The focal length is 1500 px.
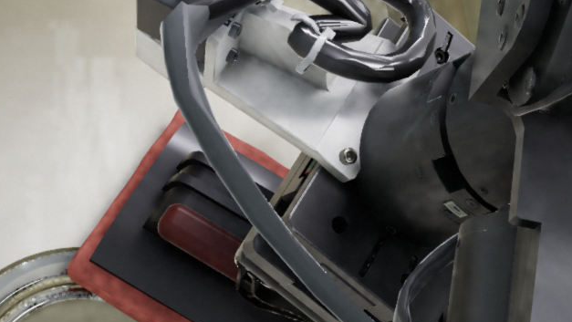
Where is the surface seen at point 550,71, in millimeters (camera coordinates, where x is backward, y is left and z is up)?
(-349, -61, 21)

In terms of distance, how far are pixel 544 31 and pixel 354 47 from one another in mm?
154

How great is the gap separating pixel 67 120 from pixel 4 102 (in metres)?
0.029

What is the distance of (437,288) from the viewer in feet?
1.653

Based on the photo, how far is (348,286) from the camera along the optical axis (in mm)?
495

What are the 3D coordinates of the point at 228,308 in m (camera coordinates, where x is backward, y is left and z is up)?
(-0.605, 0.023, -0.060)

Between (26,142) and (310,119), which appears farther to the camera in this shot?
(26,142)

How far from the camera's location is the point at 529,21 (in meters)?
0.353

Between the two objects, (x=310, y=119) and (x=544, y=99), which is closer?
(x=544, y=99)

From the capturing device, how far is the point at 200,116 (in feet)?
1.426

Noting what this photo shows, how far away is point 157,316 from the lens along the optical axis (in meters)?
0.605

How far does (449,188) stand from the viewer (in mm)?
460

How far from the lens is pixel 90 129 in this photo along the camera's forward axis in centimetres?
65.2

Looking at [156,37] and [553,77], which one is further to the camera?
[156,37]

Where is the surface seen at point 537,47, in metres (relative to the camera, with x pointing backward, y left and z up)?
(-0.361, -0.060, 0.027)

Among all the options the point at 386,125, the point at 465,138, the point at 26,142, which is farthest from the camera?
the point at 26,142

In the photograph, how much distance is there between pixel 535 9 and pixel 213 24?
0.444 feet

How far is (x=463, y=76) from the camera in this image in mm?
449

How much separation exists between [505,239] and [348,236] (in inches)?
3.73

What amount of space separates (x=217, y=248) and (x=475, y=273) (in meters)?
0.200

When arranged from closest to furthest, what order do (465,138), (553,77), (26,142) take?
(553,77), (465,138), (26,142)

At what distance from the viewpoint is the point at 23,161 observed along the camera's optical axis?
2.102 ft
